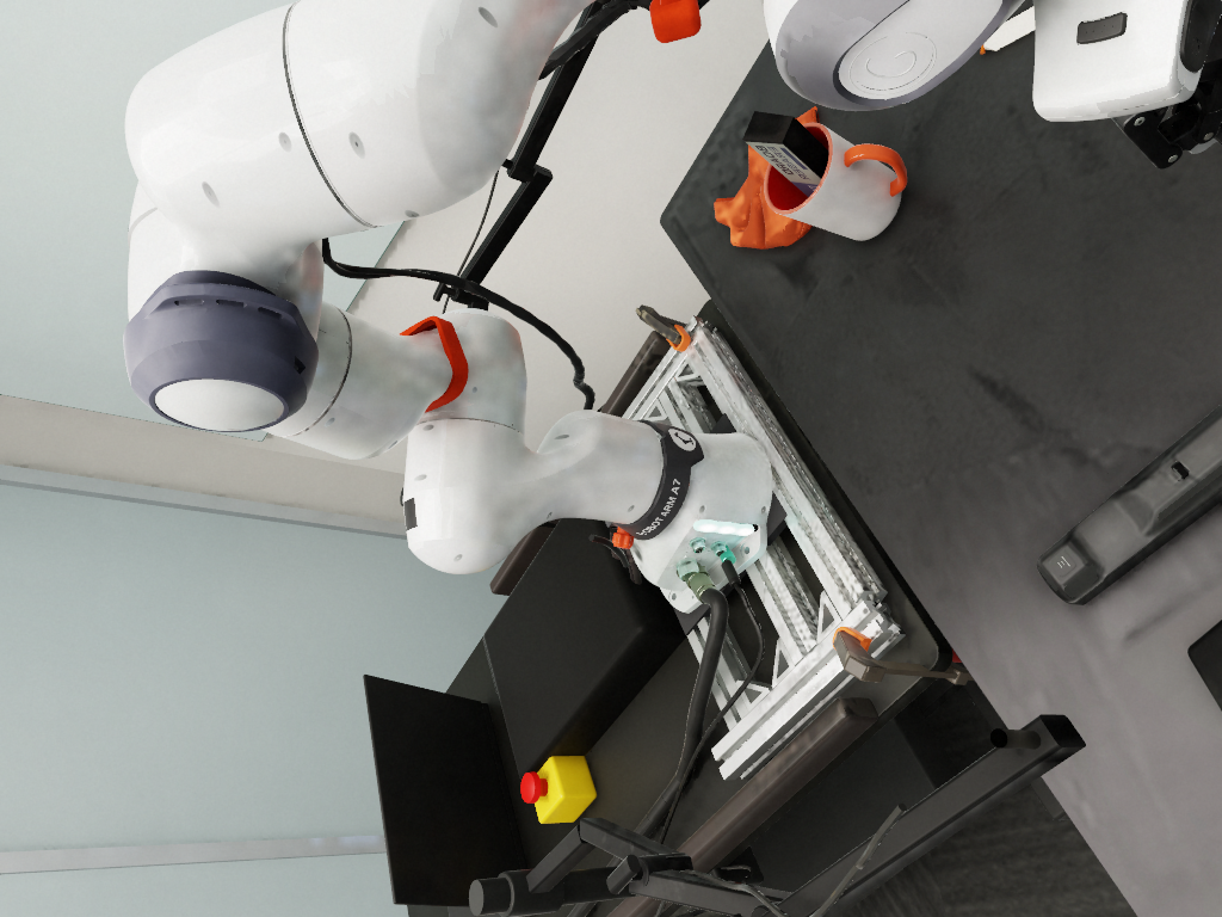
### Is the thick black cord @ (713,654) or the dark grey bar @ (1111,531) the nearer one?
dark grey bar

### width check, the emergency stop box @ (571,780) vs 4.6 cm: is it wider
Yes.

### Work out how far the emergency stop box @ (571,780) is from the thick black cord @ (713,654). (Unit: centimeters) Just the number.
36.2

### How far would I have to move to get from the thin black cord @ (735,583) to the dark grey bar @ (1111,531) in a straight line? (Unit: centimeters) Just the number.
37.7

